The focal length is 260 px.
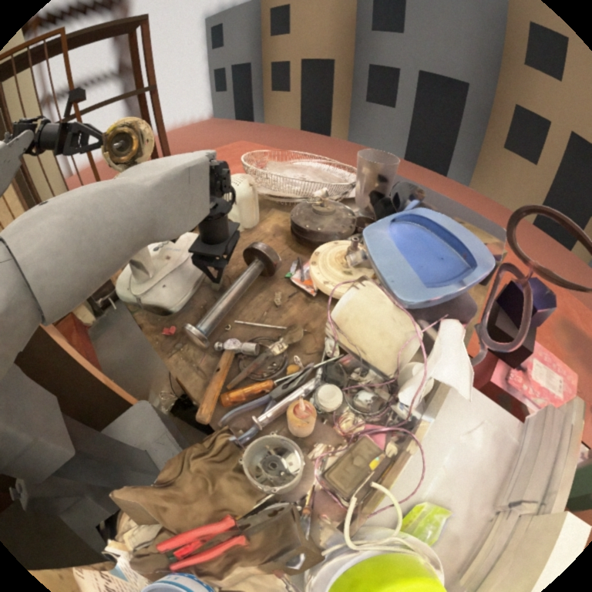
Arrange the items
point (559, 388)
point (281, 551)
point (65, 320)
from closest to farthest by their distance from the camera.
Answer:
point (281, 551) → point (559, 388) → point (65, 320)

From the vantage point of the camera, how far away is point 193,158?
0.30m

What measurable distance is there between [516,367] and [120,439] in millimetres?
1455

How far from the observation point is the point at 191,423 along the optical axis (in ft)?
3.19

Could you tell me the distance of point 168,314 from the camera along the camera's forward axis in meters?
0.53

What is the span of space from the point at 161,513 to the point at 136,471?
495mm

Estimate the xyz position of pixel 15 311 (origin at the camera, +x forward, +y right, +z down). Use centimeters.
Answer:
(11.2, -20.0, 1.1)

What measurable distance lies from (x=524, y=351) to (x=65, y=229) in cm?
102.9

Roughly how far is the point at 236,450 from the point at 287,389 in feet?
0.41

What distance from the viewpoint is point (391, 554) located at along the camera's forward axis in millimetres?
195

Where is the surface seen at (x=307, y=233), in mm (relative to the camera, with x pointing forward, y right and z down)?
(629, 29, -152)

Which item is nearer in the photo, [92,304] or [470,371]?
[470,371]

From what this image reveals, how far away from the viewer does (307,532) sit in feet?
0.80

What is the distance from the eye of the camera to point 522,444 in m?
0.35

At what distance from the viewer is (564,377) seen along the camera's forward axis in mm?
601

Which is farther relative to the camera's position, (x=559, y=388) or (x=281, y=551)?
(x=559, y=388)

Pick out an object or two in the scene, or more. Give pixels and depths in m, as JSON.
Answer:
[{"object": "blue plastic fan housing", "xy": [410, 257], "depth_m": 0.461}, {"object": "pale grooved strip", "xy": [521, 492], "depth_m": 0.253}, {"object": "small white cylinder", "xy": [325, 400], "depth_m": 0.382}, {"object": "brown rag cloth", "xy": [210, 469], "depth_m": 0.295}]

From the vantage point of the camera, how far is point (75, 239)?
0.513 ft
